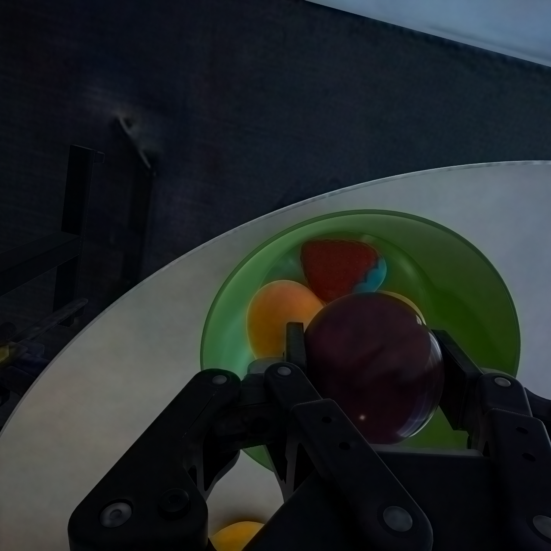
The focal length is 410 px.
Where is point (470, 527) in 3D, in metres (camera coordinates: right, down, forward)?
(0.036, 0.047, 0.075)

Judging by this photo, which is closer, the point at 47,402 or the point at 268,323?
the point at 268,323

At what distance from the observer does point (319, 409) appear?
0.097 m

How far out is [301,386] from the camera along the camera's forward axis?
114mm

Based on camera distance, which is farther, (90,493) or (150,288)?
(150,288)

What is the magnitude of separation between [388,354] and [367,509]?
0.066 m

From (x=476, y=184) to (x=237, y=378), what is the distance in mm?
212

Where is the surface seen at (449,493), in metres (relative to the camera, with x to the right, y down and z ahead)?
(0.035, 0.044, 0.083)

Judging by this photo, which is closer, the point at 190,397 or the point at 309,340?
the point at 190,397

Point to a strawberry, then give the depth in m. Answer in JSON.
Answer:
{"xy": [353, 262], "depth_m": 0.225}

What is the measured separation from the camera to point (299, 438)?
95 millimetres

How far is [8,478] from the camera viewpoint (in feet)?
1.081

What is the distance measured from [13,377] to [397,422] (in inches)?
17.70

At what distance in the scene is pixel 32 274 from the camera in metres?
1.003

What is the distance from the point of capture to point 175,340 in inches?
11.43

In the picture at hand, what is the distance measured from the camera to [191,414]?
0.101 meters

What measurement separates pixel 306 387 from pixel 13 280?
101.1cm

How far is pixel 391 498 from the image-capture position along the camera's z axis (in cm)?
7.3
